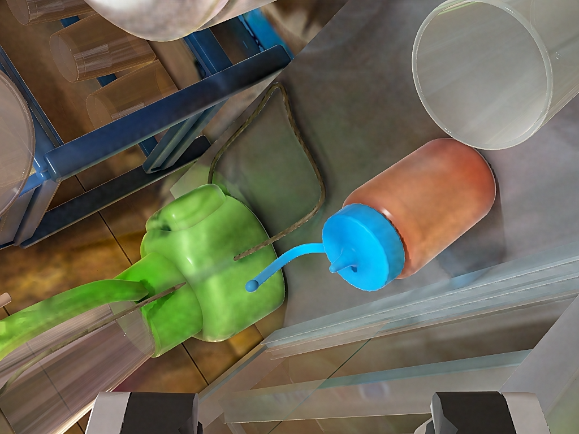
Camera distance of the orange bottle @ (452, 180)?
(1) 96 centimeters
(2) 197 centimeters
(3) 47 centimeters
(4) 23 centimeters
(3) 47 centimeters
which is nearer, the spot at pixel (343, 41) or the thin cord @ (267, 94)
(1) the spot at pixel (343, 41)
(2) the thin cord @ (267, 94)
(1) the spot at pixel (343, 41)
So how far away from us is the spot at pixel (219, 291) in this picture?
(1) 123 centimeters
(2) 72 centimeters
(2) 72 centimeters
